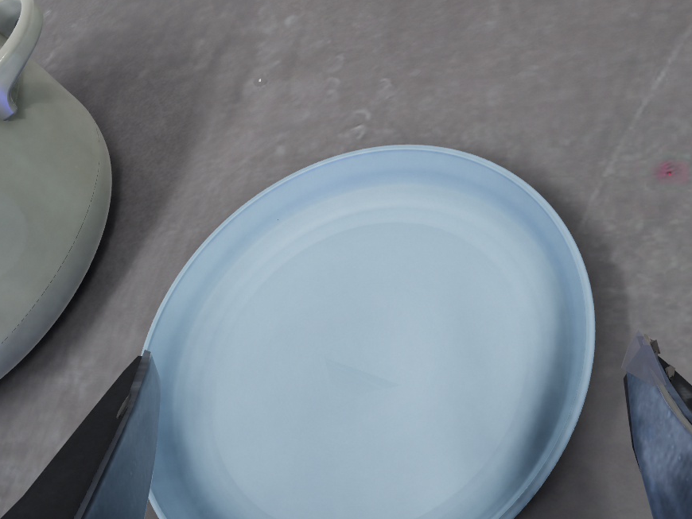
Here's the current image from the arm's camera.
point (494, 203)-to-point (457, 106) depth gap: 5.8 cm
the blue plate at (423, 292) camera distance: 29.0 cm
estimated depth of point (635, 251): 26.6 cm
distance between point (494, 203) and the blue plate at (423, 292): 4.8 cm
